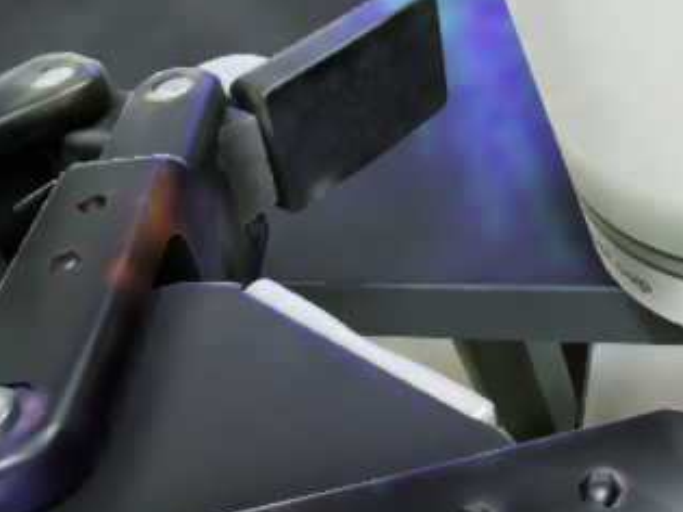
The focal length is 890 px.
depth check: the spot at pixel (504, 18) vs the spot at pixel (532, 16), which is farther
Of the spot at pixel (504, 18) and the spot at pixel (532, 16), the more remote from the camera is the spot at pixel (504, 18).

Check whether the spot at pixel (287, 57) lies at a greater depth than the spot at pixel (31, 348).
yes

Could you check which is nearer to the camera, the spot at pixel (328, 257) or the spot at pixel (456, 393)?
Between the spot at pixel (328, 257) and the spot at pixel (456, 393), the lens is nearest to the spot at pixel (456, 393).

